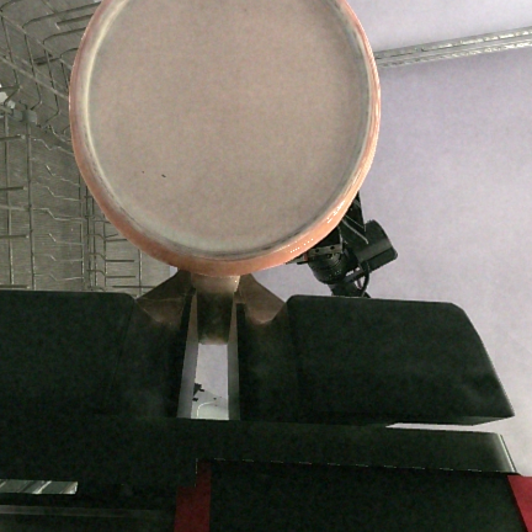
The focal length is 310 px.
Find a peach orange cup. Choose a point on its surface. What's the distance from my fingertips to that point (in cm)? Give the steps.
Where the fingertips would meet: at (215, 252), depth ≈ 14.3 cm
Peach orange cup: at (216, 94), depth ≈ 7.6 cm
Ahead = object depth − fingertip depth = 7.6 − 14.3 = -6.7 cm
Right of the fingertips ≈ 0.1 cm
Down from the fingertips ≈ -3.6 cm
Distance = √(ahead² + right² + down²) = √((-6.7)² + 0.1² + (-3.6)²) = 7.6 cm
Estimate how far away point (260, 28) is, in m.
0.073
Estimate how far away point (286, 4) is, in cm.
7.2
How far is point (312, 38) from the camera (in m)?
0.074
